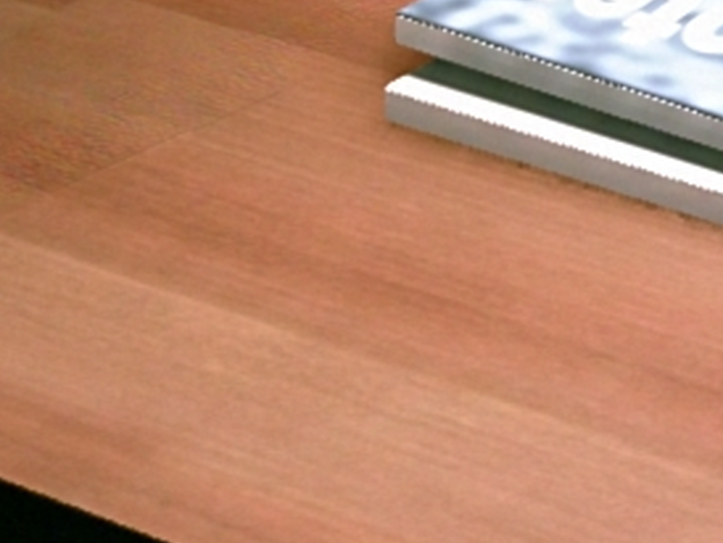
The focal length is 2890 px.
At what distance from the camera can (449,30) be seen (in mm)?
500

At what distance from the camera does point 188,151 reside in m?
0.482

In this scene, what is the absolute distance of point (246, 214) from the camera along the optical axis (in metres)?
0.463

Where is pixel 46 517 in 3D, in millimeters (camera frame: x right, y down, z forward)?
(-42, 33, 391)

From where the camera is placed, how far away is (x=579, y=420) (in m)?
0.413

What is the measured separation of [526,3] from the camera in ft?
1.678

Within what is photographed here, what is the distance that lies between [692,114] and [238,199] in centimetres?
7.7

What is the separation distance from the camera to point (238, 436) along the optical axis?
0.405 metres

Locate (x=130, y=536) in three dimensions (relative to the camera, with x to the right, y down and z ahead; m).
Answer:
(-0.030, 0.035, 0.384)

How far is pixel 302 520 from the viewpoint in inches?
15.27

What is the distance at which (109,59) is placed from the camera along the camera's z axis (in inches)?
20.17

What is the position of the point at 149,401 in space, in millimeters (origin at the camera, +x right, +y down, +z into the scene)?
(-30, 18, 412)

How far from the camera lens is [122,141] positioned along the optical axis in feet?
1.589

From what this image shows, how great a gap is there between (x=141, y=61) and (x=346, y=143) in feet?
0.153
